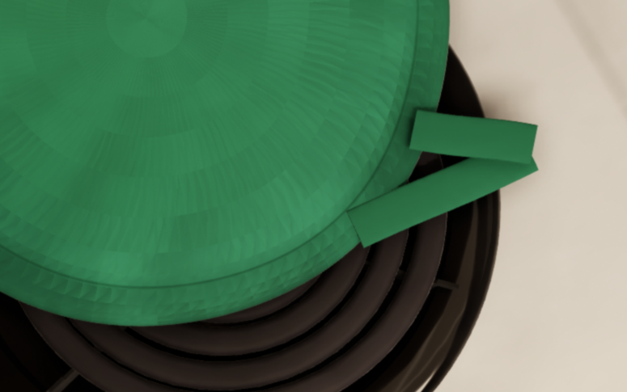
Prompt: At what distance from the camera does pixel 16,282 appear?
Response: About 72.8 cm.

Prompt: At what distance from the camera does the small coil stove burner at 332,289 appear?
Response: About 73.6 cm.

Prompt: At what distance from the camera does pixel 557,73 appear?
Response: About 76.4 cm.

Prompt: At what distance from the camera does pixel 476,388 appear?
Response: About 74.4 cm.

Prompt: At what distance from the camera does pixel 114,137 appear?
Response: About 73.9 cm.

